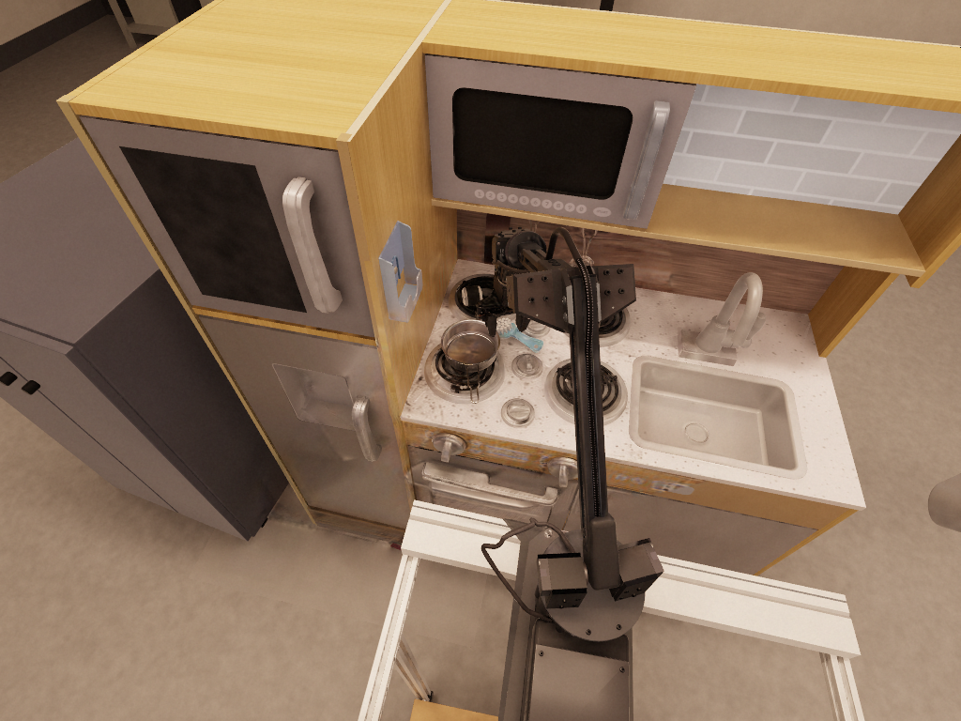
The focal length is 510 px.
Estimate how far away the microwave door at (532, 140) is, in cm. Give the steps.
Actual span ≈ 30.9 cm
Edge pixels: (429, 129), (671, 156)
Span in the image = √((671 - 429)² + (156 - 129)²) = 244 px
Depth = focal length × actual span / span in the image = 510 × 30.9 / 244 = 64.6 cm
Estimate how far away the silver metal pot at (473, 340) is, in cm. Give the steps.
Actual span ≈ 8.1 cm
Edge pixels: (442, 348), (488, 366)
Span in the image = √((488 - 442)² + (366 - 348)²) = 49 px
Depth = focal length × actual span / span in the image = 510 × 8.1 / 49 = 84.3 cm
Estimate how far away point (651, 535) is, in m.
0.95
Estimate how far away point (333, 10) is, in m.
0.64
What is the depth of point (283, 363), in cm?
76.1
